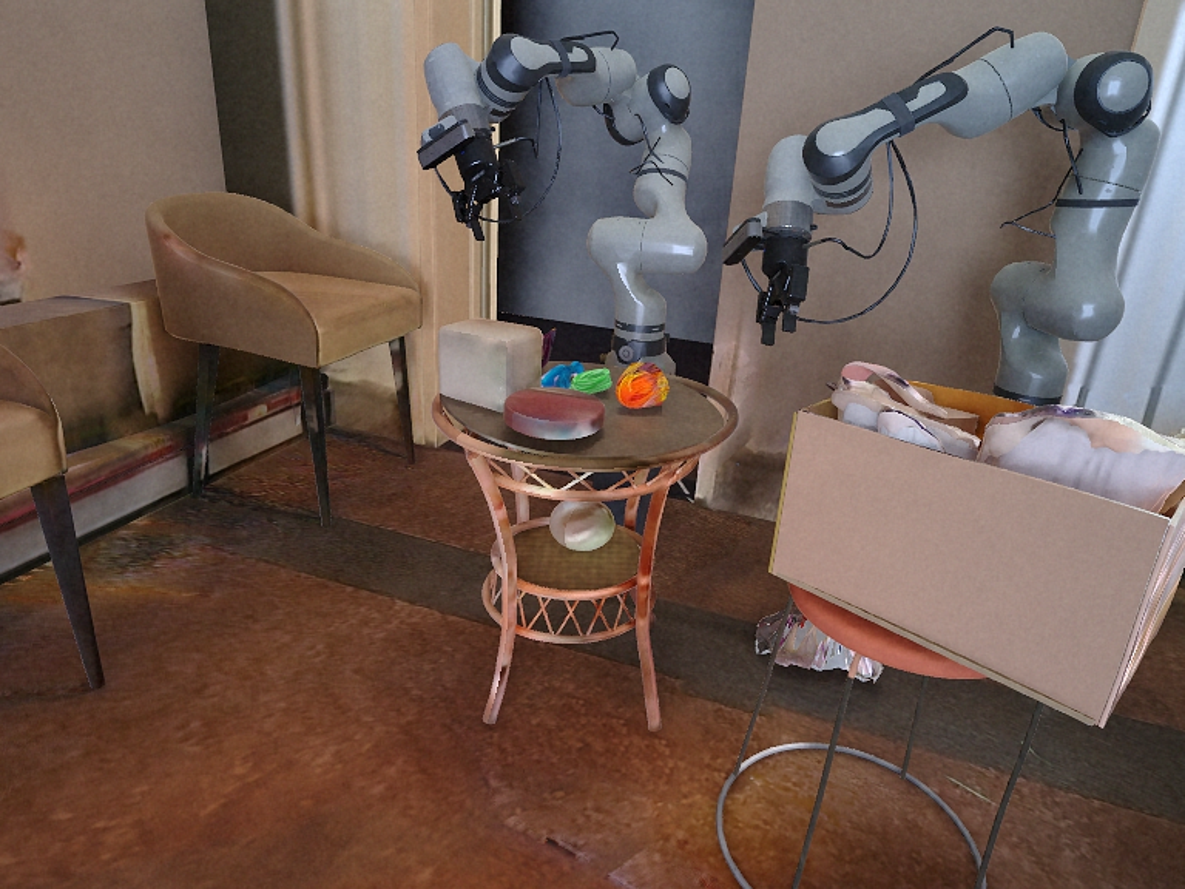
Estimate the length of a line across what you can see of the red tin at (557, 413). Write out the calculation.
Real span ≈ 14.0 cm
Edge pixels: (503, 413), (604, 413)
Apparent span = 604 - 503 = 101 px
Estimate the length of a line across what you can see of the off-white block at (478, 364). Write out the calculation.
Real span ≈ 15.5 cm
Edge pixels: (438, 363), (541, 366)
Apparent span = √((541 - 438)² + (366 - 363)²) = 103 px
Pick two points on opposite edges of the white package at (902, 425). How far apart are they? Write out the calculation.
Real span ≈ 5.9 cm
Edge pixels: (878, 418), (934, 435)
Apparent span = √((934 - 878)² + (435 - 418)²) = 59 px
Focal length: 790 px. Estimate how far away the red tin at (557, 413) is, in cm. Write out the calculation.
Distance = focal length × real span / apparent span = 790 × 14.0 / 101 = 109.5 cm
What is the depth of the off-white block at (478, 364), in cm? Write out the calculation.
Distance = focal length × real span / apparent span = 790 × 15.5 / 103 = 118.9 cm
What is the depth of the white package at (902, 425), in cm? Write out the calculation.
Distance = focal length × real span / apparent span = 790 × 5.9 / 59 = 79.0 cm
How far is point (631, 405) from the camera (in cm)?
123.6
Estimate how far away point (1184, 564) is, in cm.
88.1
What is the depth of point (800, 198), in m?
1.323
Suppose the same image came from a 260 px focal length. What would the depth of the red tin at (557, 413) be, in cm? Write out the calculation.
Distance = focal length × real span / apparent span = 260 × 14.0 / 101 = 36.0 cm
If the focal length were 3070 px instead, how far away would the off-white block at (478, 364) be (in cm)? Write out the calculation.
Distance = focal length × real span / apparent span = 3070 × 15.5 / 103 = 462.0 cm
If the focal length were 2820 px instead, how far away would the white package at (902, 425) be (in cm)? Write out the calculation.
Distance = focal length × real span / apparent span = 2820 × 5.9 / 59 = 282.0 cm
